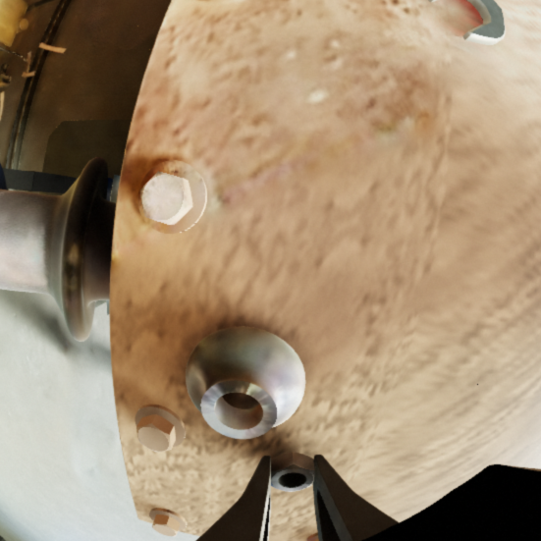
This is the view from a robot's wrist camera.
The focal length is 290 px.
Question: how far away is the hex nut at (297, 471) from the domed metal ring at (255, 373)
Give it in centimetres.
Answer: 5.4

Question: Where along the depth axis is the domed metal ring at (255, 373), counting from the camera? Give it in centimetres.
Answer: 8.4

Question: Report the depth value at the spot at pixel (472, 390). Give it in centimetres.
Answer: 10.4

Question: Looking at this photo, what's the depth of the spot at pixel (157, 468)? Give it in centimetres.
Answer: 11.5

Question: Looking at this photo, would you say the spot at pixel (287, 161) is nearer to the camera than the spot at pixel (448, 476)? Yes or no?
Answer: yes

Question: Okay, the spot at pixel (185, 73) versus the spot at pixel (480, 459): which one's closer to the camera?
Answer: spot at pixel (185, 73)

Question: what is distance of the hex nut at (297, 471) to the camera
Give it in centimetres.
Answer: 9.7

Question: The spot at pixel (296, 64) — depth? Give it in centimetres.
Answer: 8.2

